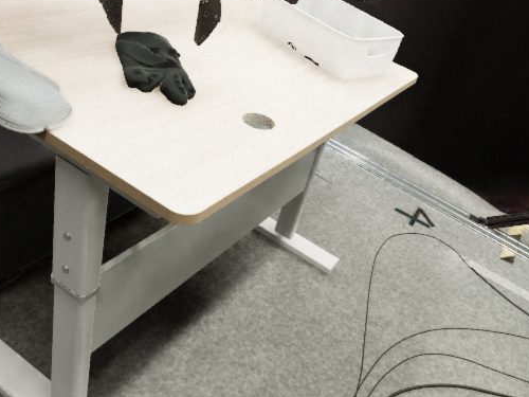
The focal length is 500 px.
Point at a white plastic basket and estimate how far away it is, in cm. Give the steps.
Location: (371, 35)
Opposite edges: (261, 0), (390, 65)
Apparent size = sqrt((390 - 261)**2 + (65 - 0)**2) = 144 px
Actual size ~ 30.2 cm
Depth = focal length * actual size / apparent size = 500 * 30.2 / 144 = 104.9 cm
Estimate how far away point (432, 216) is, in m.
1.884
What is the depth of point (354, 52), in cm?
95.8
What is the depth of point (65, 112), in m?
0.592
